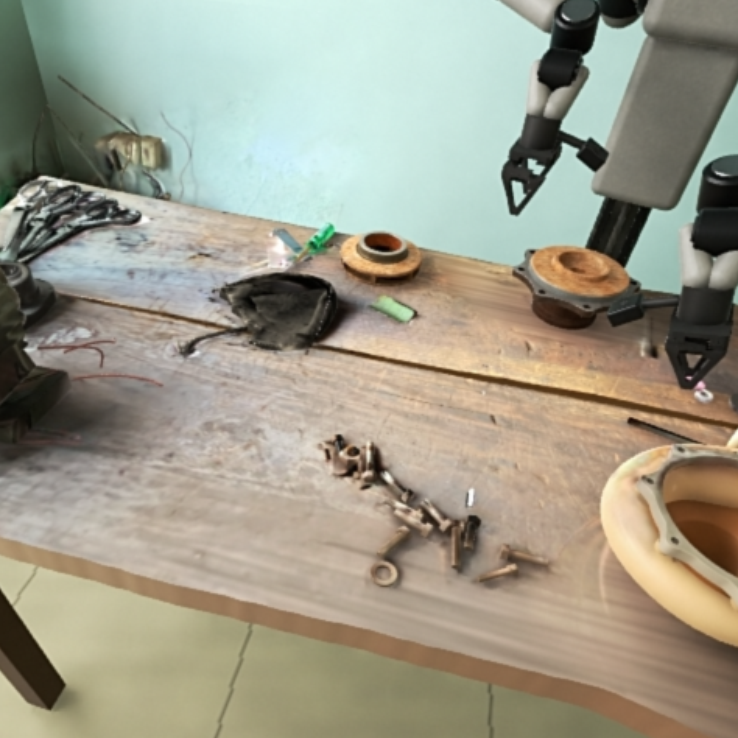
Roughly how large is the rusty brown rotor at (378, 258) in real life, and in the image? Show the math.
True span ≈ 14.1 cm
Endpoints: (341, 258), (421, 258)
Span in the image = 421 - 341 = 80 px
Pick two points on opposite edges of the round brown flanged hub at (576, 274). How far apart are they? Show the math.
True span ≈ 13.8 cm
Endpoints: (531, 307), (604, 255)
Span in the image = sqrt((604 - 531)^2 + (307 - 255)^2) = 90 px
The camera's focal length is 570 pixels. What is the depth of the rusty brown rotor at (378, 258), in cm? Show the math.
Depth = focal length * true span / span in the image = 570 * 14.1 / 80 = 100.5 cm
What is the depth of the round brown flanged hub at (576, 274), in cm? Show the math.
Depth = focal length * true span / span in the image = 570 * 13.8 / 90 = 87.4 cm
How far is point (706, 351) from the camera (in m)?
0.71
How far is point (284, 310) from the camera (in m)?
0.86
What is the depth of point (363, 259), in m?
0.97
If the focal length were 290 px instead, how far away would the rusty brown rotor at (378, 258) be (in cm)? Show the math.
Depth = focal length * true span / span in the image = 290 * 14.1 / 80 = 51.1 cm
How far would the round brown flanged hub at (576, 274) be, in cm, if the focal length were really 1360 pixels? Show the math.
Depth = focal length * true span / span in the image = 1360 * 13.8 / 90 = 208.5 cm
